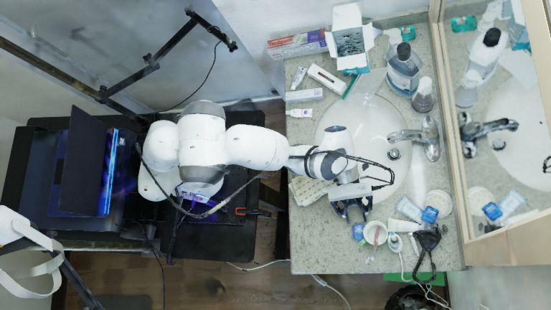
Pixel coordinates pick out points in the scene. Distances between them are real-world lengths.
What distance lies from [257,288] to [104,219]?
1.005 metres

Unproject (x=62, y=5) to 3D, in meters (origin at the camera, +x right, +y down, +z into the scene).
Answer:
(-0.852, -0.597, 1.662)

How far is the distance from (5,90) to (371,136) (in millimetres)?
1766

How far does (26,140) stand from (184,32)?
998 millimetres

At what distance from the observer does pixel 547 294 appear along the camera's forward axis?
23.54 inches

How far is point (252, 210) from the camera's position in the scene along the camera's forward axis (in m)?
1.546

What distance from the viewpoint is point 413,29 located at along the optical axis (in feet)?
4.989

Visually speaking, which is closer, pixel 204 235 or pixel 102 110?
pixel 204 235

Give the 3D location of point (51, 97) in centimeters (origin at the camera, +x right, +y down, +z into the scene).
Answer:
(-115.0, -29.6, 213.6)

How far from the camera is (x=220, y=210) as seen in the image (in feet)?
5.301

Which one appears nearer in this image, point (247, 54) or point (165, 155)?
point (165, 155)

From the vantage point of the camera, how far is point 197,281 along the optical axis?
2436 millimetres

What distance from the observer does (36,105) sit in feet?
7.343

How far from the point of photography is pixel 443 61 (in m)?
1.332

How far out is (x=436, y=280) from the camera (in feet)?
5.604

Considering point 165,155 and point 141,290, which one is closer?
point 165,155

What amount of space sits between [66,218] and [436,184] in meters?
1.451
